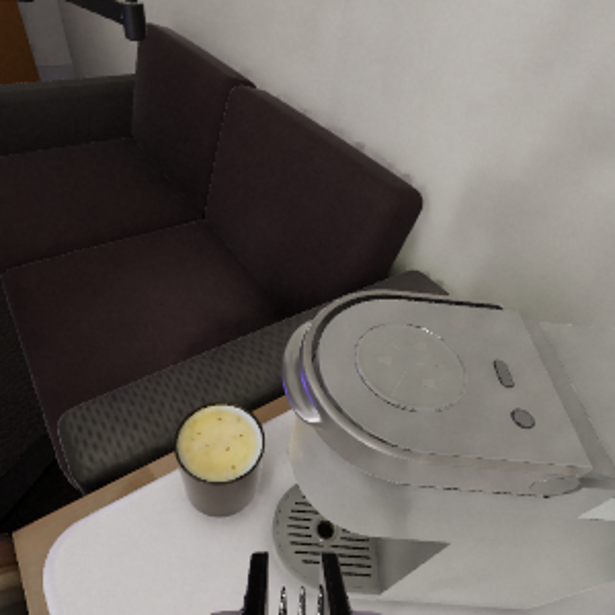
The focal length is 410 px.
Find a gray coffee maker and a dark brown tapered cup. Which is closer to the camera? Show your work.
Gray coffee maker: pixel (376, 404), depth ~ 19.9 cm
Dark brown tapered cup: pixel (214, 445), depth ~ 40.2 cm
Depths: 19.9 < 40.2
Closer: gray coffee maker
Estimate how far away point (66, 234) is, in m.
1.143
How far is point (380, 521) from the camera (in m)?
0.240
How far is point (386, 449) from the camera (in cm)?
18.3
